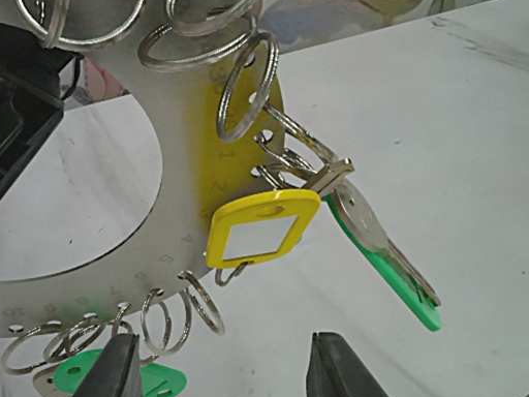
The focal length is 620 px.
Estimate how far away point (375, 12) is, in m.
0.630
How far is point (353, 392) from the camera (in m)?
0.086
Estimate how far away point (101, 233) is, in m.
0.431
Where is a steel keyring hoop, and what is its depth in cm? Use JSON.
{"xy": [212, 128], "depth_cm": 12.9}
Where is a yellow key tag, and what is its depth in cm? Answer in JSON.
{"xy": [242, 220], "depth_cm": 12.2}
